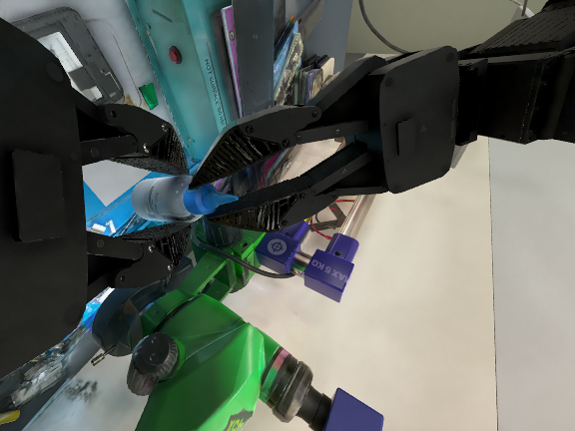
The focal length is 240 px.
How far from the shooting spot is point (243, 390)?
178mm

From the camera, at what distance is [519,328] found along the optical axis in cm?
36.9

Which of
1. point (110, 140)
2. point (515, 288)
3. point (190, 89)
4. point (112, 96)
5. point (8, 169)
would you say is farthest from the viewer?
point (515, 288)

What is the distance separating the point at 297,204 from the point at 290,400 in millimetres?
168

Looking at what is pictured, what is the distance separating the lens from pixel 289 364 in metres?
0.219

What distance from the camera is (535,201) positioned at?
54.6 centimetres

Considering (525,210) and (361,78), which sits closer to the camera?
(361,78)

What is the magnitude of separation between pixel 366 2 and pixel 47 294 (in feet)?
5.538

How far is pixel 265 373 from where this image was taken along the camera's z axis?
0.685ft

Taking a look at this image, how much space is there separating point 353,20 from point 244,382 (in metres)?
1.681

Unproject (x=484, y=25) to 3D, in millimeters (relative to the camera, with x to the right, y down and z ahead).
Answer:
(850, -845, 1157)

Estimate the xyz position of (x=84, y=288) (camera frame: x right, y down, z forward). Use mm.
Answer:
(-63, 22, 64)

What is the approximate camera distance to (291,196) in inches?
6.64

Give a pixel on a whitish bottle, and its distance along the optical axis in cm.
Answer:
[145, 194], 17.7 cm

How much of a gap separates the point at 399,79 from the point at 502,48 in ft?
0.346

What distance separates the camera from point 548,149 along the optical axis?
0.676 meters

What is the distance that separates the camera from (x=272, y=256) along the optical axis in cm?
30.3

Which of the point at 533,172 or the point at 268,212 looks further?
the point at 533,172
